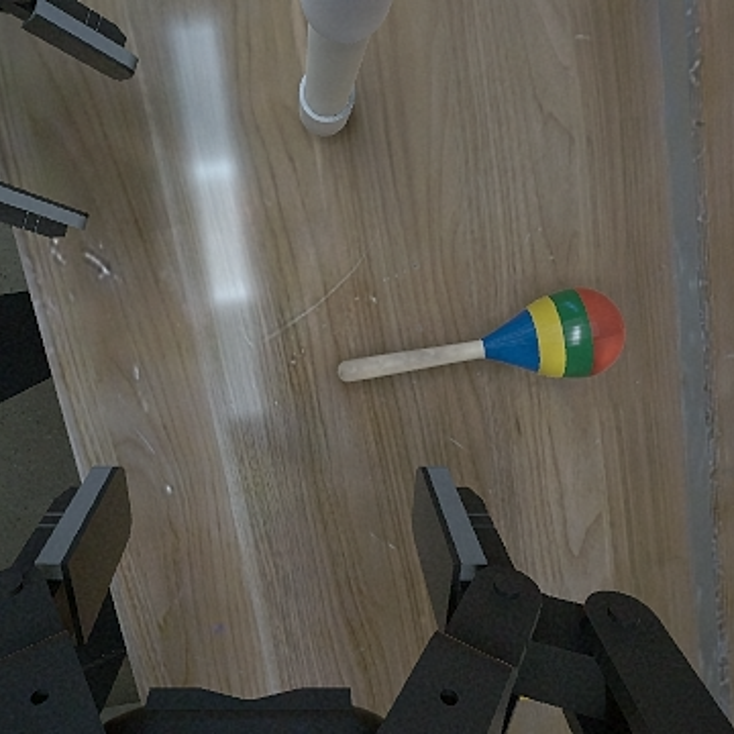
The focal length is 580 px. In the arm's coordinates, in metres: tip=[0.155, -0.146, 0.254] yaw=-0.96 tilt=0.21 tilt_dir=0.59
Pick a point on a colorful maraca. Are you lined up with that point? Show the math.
Colorful maraca: pixel (586, 345)
Where the gripper would land: (288, 336)
Gap right in the picture ≈ 0.187 m
Gap up in the picture ≈ 0.004 m
Picture right, in the arm's axes = (cos(yaw), sin(yaw)) = (cos(-0.96), sin(-0.96)) = (0.574, -0.819)
Picture up, in the arm's axes = (-sin(yaw), cos(yaw)) = (0.819, 0.574)
Move = gap right · picture right + gap up · picture up = 0.187 · (0.574, -0.819) + 0.004 · (0.819, 0.574) = (0.111, -0.151) m
New position = tip + move = (0.155, -0.146) + (0.111, -0.151) = (0.266, -0.297) m
Distance to move = √(0.111² + (-0.151)²) = 0.187 m
Lined up (within 0.02 m)? 0.187 ≥ 0.02, so no
